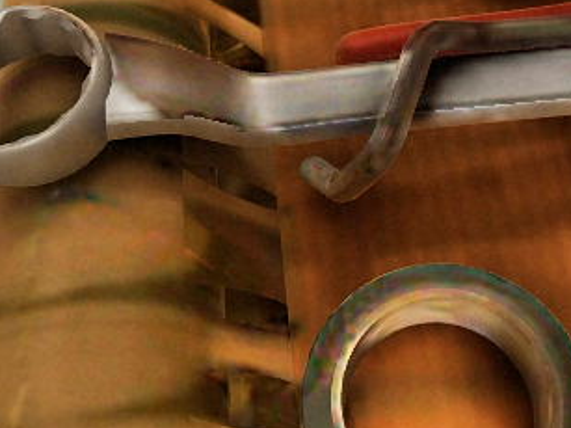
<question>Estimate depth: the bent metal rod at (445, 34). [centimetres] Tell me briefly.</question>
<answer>Maybe 13.3 centimeters.</answer>
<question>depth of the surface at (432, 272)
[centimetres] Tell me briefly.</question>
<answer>The surface at (432, 272) sits about 13.0 centimeters away.</answer>
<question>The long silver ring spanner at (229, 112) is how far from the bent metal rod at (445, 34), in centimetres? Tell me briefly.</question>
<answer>About 4.4 centimeters, straight-line.</answer>
